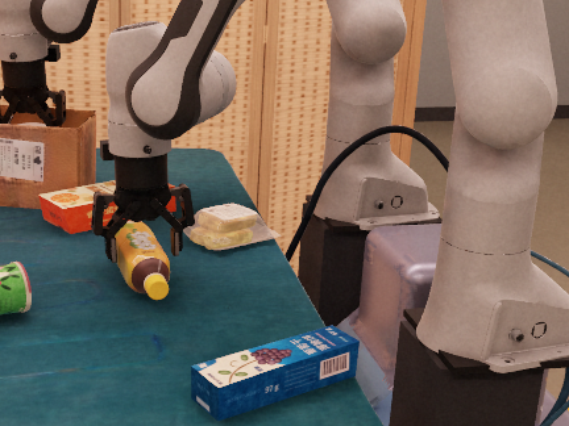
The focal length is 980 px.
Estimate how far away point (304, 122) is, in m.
2.679
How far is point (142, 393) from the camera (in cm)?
113.4
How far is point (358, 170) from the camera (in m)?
1.661
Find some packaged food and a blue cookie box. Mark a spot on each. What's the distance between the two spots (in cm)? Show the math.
Packaged food: at (235, 229), depth: about 155.7 cm
Blue cookie box: at (324, 355), depth: about 114.6 cm
Difference across the image: about 17.6 cm
Depth difference = 155.7 - 114.6 = 41.1 cm
Total distance = sqrt(difference across the image^2 + depth difference^2) = sqrt(17.6^2 + 41.1^2) = 44.7 cm
